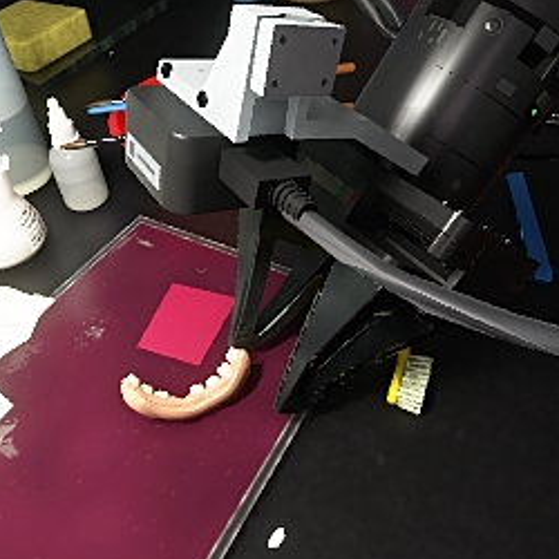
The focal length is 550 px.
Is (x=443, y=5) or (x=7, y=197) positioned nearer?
(x=443, y=5)

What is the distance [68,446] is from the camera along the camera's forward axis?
22.6cm

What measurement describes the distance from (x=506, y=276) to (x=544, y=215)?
160 mm

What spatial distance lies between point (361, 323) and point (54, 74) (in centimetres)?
42.7

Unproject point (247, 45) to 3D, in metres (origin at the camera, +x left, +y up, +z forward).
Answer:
(0.008, 0.052, 0.124)

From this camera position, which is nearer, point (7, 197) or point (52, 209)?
point (7, 197)

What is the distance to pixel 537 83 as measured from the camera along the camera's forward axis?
178 mm

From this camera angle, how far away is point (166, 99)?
15.9cm

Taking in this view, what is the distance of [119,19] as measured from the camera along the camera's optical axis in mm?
571

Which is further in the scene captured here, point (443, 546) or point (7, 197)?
point (7, 197)

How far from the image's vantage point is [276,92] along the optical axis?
124 mm

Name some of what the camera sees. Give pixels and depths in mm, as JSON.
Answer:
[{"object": "pink dental model", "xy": [233, 385], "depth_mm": 230}]

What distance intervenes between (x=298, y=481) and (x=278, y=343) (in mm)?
68

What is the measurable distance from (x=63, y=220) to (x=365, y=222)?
0.233 metres

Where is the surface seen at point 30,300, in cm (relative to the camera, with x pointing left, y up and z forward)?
(13.5, -1.2, 28.1)

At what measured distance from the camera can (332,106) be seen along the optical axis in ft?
0.514

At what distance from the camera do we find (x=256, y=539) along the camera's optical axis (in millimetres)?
201

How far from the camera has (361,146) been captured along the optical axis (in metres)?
0.189
